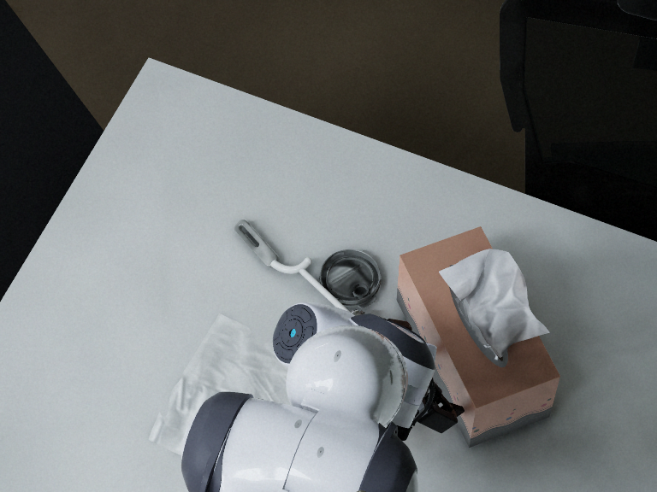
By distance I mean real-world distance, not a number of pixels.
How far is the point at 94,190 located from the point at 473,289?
22.86 inches

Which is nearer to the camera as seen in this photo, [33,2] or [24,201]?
[24,201]

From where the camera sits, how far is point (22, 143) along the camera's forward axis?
98.13 inches

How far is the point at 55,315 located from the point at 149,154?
28.3 cm

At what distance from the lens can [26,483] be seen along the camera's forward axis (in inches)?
87.48

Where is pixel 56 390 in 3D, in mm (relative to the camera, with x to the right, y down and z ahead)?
(-357, 190, 2288)

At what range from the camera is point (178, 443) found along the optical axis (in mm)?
2247

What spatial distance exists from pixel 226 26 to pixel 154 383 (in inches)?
52.85

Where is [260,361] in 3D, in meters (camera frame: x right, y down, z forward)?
(-0.090, 0.153, 2.310)

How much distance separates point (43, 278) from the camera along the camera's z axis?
2374mm

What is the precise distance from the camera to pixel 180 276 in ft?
7.79

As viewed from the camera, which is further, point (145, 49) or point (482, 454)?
point (145, 49)

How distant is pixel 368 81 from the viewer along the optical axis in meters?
3.42

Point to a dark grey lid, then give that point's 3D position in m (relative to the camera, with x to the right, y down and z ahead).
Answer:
(344, 281), at (0.021, 0.048, 2.364)

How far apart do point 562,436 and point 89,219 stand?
71.4 centimetres

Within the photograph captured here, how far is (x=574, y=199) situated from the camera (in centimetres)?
253.7

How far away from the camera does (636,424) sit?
7.434 ft

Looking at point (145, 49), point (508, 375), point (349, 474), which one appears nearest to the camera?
point (349, 474)
